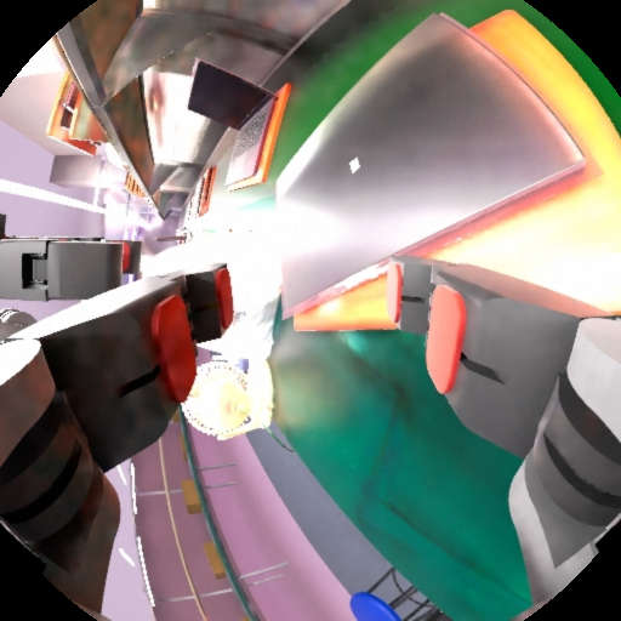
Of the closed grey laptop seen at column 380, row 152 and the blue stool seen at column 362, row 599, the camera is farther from the blue stool.
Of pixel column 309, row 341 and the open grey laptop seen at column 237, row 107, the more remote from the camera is the open grey laptop seen at column 237, row 107.
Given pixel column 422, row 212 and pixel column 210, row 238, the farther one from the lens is pixel column 210, row 238.
